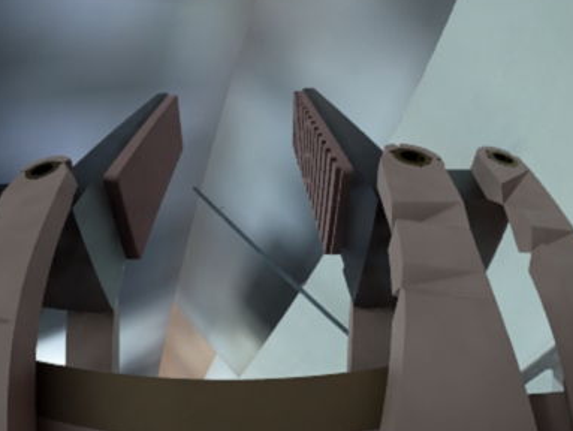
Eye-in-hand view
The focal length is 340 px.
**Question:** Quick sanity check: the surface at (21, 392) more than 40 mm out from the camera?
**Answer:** No.

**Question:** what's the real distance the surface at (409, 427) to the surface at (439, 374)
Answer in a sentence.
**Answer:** I get 4 mm.

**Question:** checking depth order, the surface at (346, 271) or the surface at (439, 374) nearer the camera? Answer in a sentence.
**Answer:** That would be the surface at (439, 374).

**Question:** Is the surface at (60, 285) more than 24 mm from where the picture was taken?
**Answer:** Yes.

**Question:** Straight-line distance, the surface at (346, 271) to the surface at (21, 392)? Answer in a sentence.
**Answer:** The distance is about 55 mm.

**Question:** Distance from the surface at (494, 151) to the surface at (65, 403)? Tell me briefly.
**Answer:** roughly 66 mm

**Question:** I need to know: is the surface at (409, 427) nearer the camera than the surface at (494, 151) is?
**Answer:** Yes.

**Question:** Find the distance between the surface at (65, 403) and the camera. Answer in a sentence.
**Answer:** I'd estimate 19 mm.

